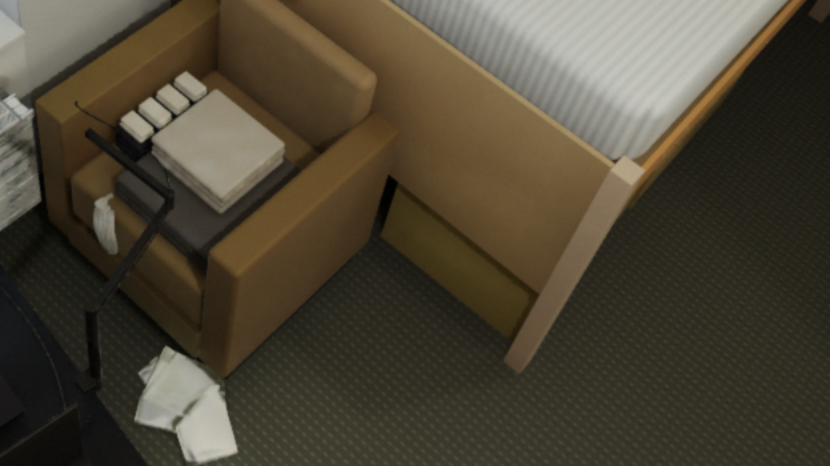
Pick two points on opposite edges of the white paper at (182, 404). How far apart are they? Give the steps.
Real size ≈ 36.5 cm
Opposite edges: (141, 370), (236, 448)
Apparent size = sqrt((236 - 141)^2 + (448 - 370)^2) = 123 px
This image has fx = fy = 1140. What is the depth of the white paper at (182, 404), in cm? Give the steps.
Distance = focal length * real size / apparent size = 1140 * 36.5 / 123 = 338.3 cm
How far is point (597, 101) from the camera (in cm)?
265.9
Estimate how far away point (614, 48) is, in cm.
269.6
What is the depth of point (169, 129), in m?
3.052
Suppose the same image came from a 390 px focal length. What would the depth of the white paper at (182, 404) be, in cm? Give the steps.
Distance = focal length * real size / apparent size = 390 * 36.5 / 123 = 115.7 cm
